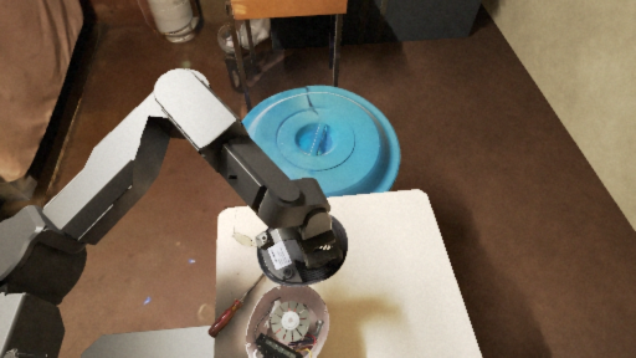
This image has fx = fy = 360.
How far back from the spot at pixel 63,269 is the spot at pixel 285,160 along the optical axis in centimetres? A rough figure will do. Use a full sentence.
Along the optical axis, the spot at pixel 285,160 is offset behind the spot at pixel 63,269 by 59cm.
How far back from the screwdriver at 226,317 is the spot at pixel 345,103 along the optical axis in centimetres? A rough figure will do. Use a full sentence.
Along the optical axis, the spot at pixel 345,103 is offset behind the screwdriver at 226,317 by 44cm.
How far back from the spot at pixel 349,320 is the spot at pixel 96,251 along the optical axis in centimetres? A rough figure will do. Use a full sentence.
Along the optical axis, the spot at pixel 96,251 is offset behind the spot at pixel 349,320 by 98cm.
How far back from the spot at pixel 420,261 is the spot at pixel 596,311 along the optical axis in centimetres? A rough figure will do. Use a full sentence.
Along the optical axis, the spot at pixel 596,311 is offset behind the spot at pixel 420,261 by 75cm.
